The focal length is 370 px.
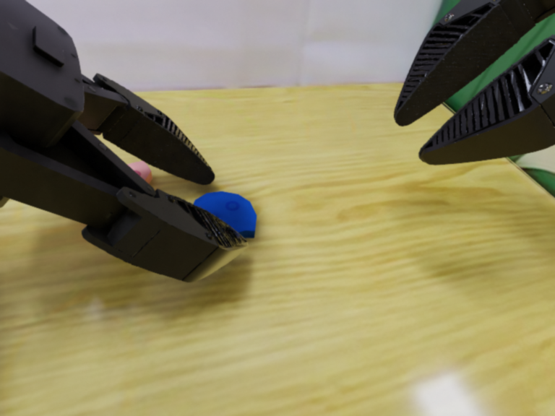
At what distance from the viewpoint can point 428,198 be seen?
0.30 m

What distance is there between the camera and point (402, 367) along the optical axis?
0.645 feet

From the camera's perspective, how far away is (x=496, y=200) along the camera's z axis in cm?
30.9

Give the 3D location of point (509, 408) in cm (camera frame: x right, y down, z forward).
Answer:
(11.8, 10.2, 18.8)

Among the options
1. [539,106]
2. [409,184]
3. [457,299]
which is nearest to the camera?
[539,106]

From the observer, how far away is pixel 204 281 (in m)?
0.22

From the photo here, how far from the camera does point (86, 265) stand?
219 mm

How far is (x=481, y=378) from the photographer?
0.648ft

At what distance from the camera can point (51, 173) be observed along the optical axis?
127 millimetres

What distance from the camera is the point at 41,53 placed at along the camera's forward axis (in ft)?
0.45

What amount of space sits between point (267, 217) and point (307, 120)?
14.3 cm

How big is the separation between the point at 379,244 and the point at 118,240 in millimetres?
173

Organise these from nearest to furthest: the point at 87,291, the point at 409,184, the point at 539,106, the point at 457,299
the point at 539,106 < the point at 87,291 < the point at 457,299 < the point at 409,184

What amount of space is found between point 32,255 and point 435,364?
0.24m

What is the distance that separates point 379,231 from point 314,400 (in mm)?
129

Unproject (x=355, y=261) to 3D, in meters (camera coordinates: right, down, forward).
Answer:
(0.051, 0.035, 0.245)

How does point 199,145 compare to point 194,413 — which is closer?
point 194,413

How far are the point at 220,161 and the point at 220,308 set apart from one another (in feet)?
0.44

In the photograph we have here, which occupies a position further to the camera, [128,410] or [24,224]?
[24,224]

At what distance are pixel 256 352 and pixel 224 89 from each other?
28.6 cm

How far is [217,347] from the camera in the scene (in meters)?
0.19

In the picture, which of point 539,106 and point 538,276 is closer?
point 539,106

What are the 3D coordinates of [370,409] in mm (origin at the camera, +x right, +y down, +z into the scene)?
(45, 98, 180)
